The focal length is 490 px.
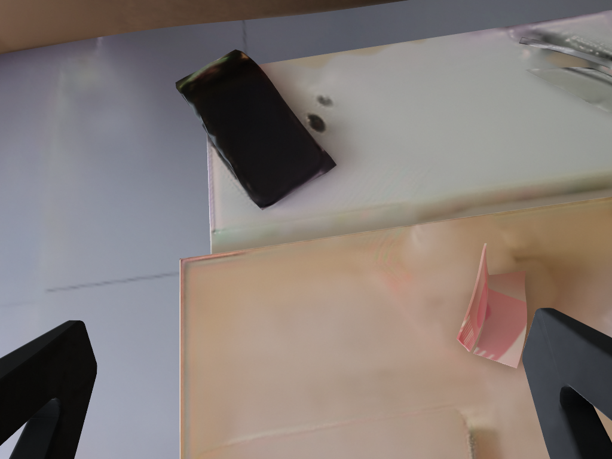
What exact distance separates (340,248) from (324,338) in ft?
0.235

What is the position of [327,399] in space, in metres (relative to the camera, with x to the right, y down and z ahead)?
(0.015, 0.121, 0.353)

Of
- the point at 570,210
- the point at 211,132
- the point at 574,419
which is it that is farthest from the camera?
the point at 211,132

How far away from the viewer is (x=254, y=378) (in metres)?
0.364

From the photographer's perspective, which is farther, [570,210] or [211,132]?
[211,132]

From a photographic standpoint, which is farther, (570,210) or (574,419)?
(570,210)

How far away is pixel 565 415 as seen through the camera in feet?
0.284

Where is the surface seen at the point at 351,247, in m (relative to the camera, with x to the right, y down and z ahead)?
(0.036, 0.014, 0.391)

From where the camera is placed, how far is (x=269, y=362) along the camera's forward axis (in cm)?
36.7

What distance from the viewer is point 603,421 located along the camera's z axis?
0.328 metres

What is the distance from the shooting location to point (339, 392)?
35.3 centimetres

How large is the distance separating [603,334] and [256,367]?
12.20 inches

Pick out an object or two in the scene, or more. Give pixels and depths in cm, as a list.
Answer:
- red folded banknote [510, 326]: 34.8 cm
- metal utensil [536, 43]: 45.1 cm

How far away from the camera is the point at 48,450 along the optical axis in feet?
0.280

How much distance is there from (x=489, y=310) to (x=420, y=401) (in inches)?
3.25

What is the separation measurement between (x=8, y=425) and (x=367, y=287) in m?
0.318

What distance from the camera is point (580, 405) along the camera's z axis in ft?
0.287

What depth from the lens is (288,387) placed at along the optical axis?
359mm
